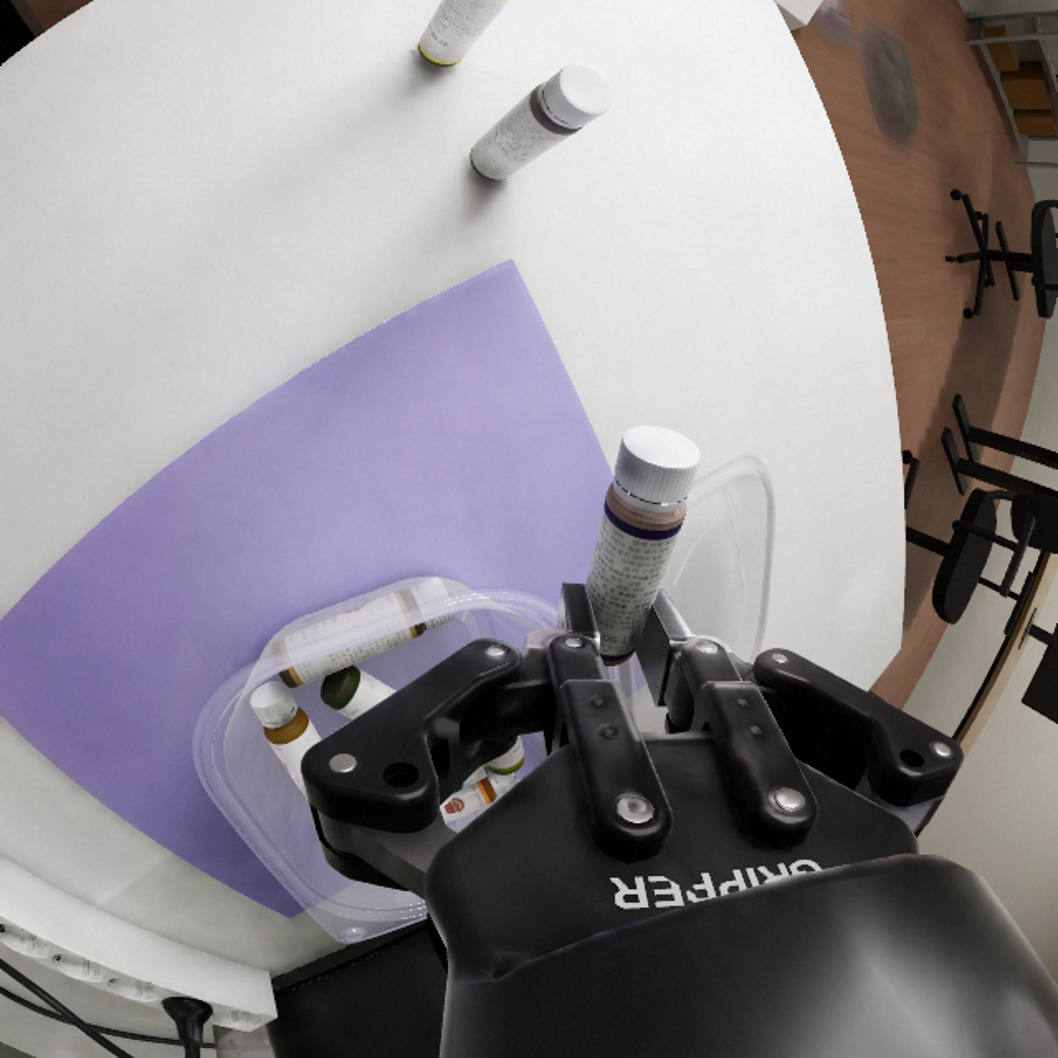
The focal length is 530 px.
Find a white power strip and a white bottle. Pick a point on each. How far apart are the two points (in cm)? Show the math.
White power strip: pixel (118, 959), depth ≈ 17.9 cm
White bottle: pixel (614, 567), depth ≈ 14.1 cm
Difference in the image plane ≈ 38.7 cm
Depth difference = 17.9 - 14.1 = 3.8 cm
Straight-line distance = √(difference in the image plane² + depth difference²) = √(38.7² + 3.8²) = 38.9 cm
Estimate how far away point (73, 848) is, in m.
0.185
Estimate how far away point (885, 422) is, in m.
0.383
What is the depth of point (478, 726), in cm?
11.8
